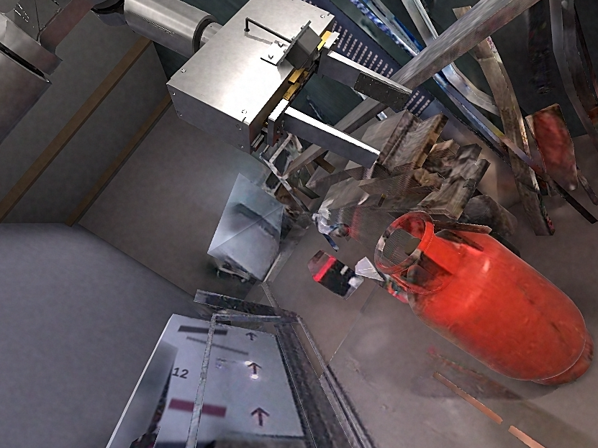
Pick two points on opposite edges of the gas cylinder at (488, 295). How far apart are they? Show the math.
True size: about 28.9 cm
Endpoints: (455, 345), (516, 256)
Size in the image = sqrt((516 - 455)^2 + (345 - 256)^2) = 108 px
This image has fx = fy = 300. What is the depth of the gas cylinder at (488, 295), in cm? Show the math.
Depth = focal length * true size / size in the image = 300 * 28.9 / 108 = 80.3 cm
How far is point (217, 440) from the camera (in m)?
1.253
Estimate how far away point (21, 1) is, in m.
0.282
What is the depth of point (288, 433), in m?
1.378
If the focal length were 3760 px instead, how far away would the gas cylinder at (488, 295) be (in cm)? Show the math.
Depth = focal length * true size / size in the image = 3760 * 28.9 / 108 = 1006.1 cm
